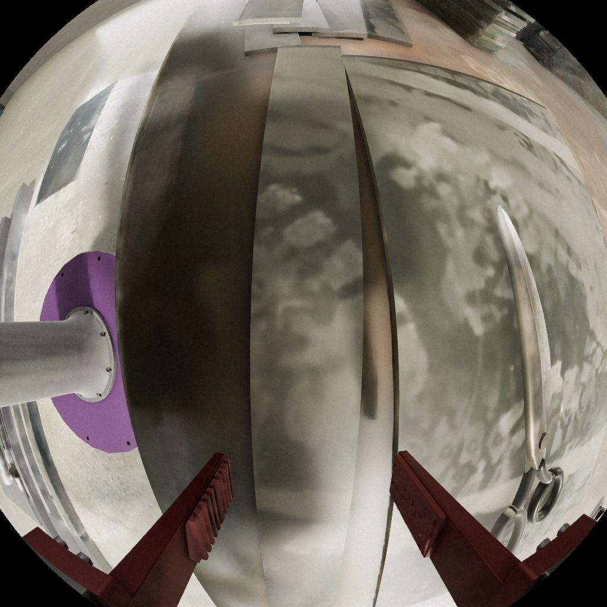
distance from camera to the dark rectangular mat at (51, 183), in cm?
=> 86.6 cm
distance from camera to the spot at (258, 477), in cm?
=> 10.9 cm
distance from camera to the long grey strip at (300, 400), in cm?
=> 11.2 cm
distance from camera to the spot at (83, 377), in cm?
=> 39.8 cm
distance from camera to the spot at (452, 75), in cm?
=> 12.9 cm
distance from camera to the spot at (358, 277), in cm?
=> 11.6 cm
